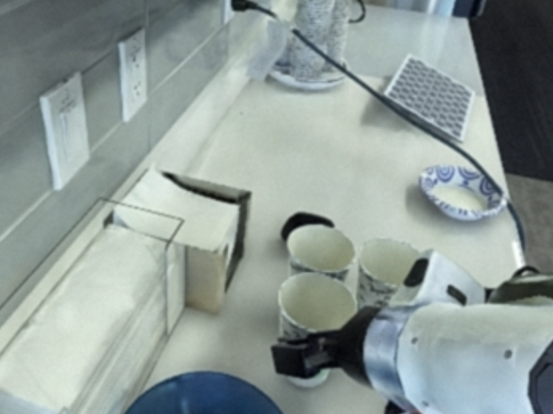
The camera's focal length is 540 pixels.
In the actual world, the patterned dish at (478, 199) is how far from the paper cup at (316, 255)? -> 420 mm.
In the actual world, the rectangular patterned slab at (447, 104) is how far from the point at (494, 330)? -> 1023 mm.
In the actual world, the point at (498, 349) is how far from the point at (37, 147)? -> 443 mm.
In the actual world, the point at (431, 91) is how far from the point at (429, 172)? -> 373 mm.
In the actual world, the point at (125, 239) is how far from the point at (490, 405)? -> 448 mm.
